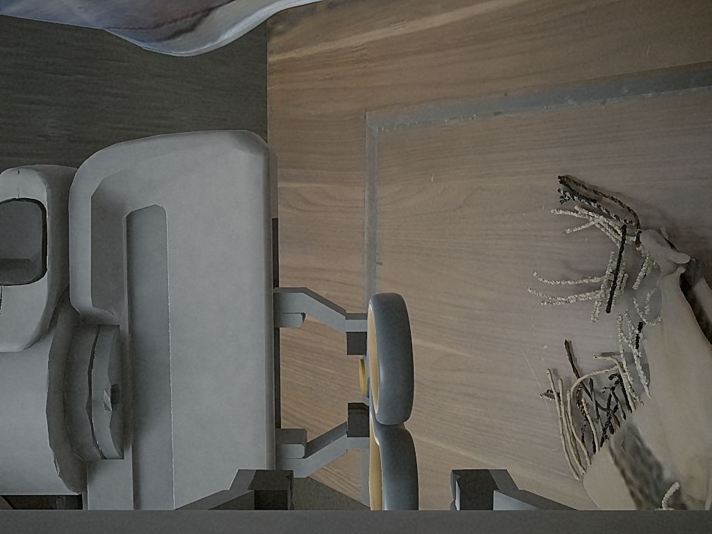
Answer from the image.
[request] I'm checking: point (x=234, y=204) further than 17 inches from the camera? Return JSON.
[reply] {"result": false}
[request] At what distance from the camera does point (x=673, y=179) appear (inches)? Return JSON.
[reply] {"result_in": 22}
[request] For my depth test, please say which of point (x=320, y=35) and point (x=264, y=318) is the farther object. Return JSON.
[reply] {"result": "point (x=320, y=35)"}
